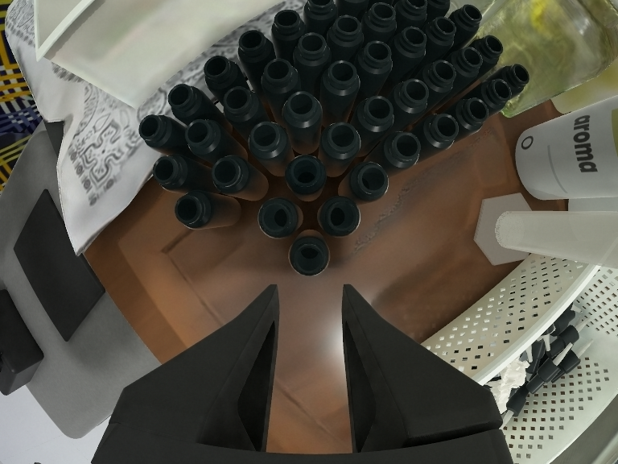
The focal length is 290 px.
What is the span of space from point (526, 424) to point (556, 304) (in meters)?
0.135

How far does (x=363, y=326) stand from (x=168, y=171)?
116 millimetres

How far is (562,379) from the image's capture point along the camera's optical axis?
161 mm

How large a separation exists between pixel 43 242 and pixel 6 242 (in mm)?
141

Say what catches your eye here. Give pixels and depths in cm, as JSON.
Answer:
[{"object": "black pump", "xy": [558, 343], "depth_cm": 16.2}, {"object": "small black bottle", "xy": [308, 246], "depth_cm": 11.9}, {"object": "white measuring cylinder", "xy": [517, 237], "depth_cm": 15.2}]

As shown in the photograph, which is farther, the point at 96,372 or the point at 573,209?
the point at 96,372

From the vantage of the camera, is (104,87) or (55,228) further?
(55,228)

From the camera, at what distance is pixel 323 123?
0.174 meters

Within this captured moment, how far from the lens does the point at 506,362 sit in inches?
4.22

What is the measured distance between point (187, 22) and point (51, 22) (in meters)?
0.090

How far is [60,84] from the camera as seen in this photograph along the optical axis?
16.9cm

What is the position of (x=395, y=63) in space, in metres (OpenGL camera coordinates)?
(0.045, 0.088, -0.132)

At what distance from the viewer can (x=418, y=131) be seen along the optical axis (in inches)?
5.10

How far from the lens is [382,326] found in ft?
0.240

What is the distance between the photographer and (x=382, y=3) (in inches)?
4.43

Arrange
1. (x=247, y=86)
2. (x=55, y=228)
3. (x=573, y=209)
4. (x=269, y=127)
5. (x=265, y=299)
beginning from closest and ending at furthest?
(x=265, y=299)
(x=269, y=127)
(x=247, y=86)
(x=573, y=209)
(x=55, y=228)

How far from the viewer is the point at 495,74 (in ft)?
0.417

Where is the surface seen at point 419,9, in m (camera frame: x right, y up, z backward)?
(0.057, 0.114, -0.113)
